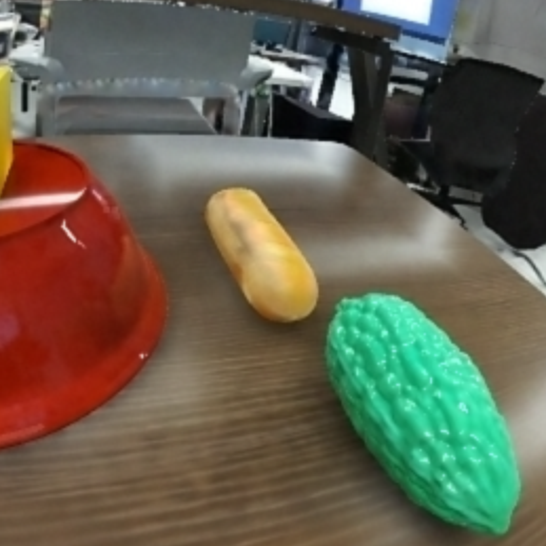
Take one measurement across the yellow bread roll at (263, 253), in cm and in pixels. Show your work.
Actual size ~ 3.0 cm
Edge pixels: (233, 273), (288, 237)
Apparent size = sqrt((288 - 233)**2 + (273 - 237)**2) = 66 px
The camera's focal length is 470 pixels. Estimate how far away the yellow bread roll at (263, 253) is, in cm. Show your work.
Depth = focal length * actual size / apparent size = 470 * 3.0 / 66 = 21.4 cm
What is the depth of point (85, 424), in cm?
13.7
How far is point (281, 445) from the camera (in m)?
0.147
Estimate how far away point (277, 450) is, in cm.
14.5
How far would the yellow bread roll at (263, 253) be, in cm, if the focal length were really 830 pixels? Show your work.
Depth = focal length * actual size / apparent size = 830 * 3.0 / 66 = 37.7 cm
